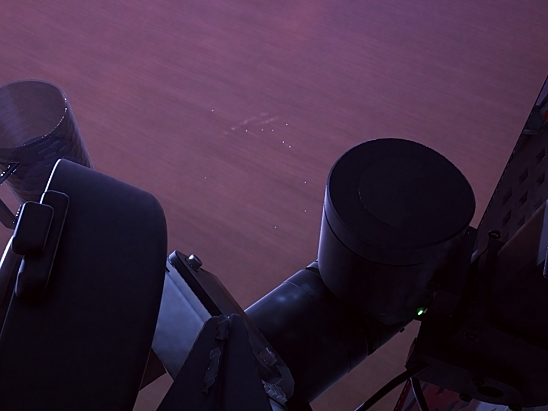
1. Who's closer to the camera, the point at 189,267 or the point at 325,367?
The point at 189,267
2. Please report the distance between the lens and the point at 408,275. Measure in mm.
236 mm
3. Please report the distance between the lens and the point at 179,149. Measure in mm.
540 mm
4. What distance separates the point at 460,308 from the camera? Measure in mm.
279 mm
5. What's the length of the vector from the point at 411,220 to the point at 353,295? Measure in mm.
52 mm
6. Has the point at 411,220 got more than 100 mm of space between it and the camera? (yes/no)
Yes
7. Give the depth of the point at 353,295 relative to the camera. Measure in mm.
259 mm
